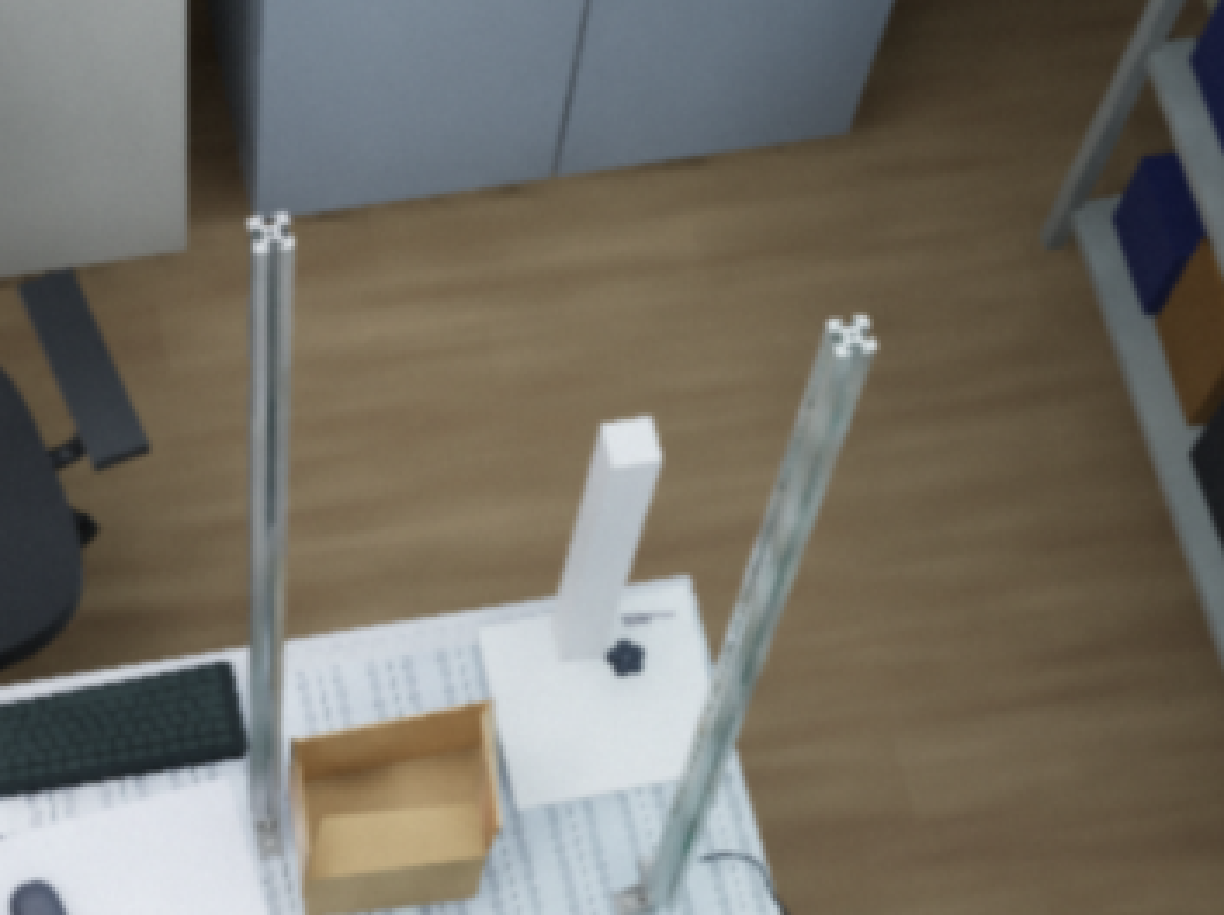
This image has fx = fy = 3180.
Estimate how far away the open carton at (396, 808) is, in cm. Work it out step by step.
Actual span: about 22.0 cm
Endpoints: (292, 822), (498, 796)
Span in pixels = sqrt((498 - 292)^2 + (822 - 796)^2) = 208 px
Distance = focal length * actual span / span in pixels = 3180 * 22.0 / 208 = 336.3 cm
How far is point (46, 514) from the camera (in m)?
3.964
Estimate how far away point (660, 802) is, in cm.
351.5
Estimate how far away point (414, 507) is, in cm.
449.7
